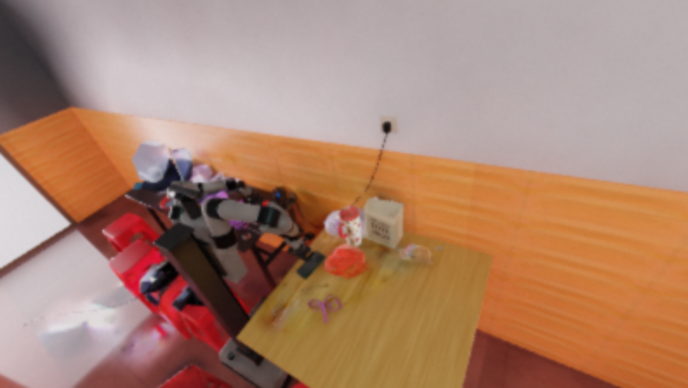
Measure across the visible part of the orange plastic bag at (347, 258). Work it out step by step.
Physical size ≈ 17.5 cm
Edge pixels: (333, 273), (357, 249)
Size in pixels = √((357 - 333)² + (273 - 249)²) = 34 px
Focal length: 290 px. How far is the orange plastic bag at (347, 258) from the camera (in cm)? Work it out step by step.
Distance = focal length · physical size / size in pixels = 290 · 17.5 / 34 = 149.3 cm
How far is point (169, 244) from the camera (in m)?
1.157
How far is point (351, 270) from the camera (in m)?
1.492
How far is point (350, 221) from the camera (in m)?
1.485
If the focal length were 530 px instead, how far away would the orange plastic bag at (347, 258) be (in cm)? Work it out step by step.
Distance = focal length · physical size / size in pixels = 530 · 17.5 / 34 = 272.8 cm
